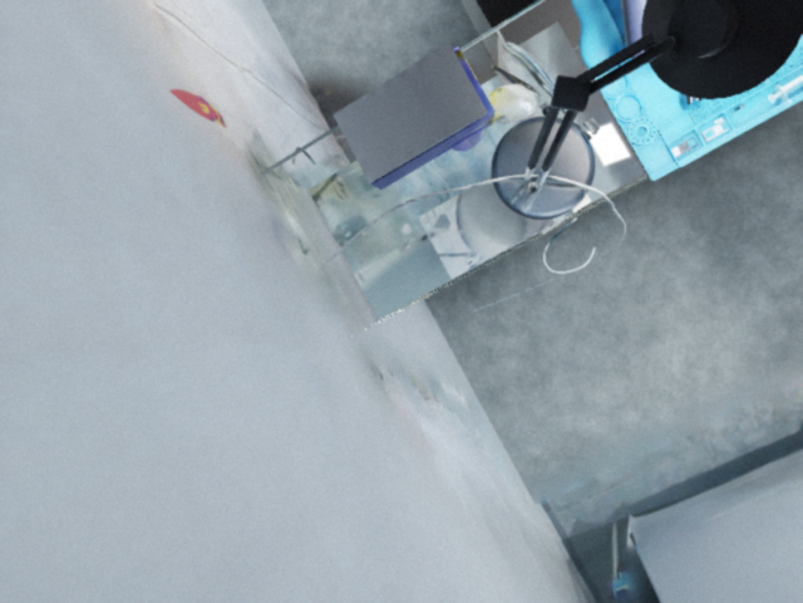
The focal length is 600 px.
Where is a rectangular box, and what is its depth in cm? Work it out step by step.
Pixel: (433, 91)
Endpoints: (354, 155), (479, 84)
Span in the image = √((479 - 354)² + (155 - 84)²) = 144 px
Physical span ≈ 19.9 cm
Distance from the camera = focal length × physical span / span in the image = 600 × 19.9 / 144 = 82.9 cm
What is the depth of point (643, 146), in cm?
86.7
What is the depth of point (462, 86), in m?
0.810
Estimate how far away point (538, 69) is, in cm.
87.9
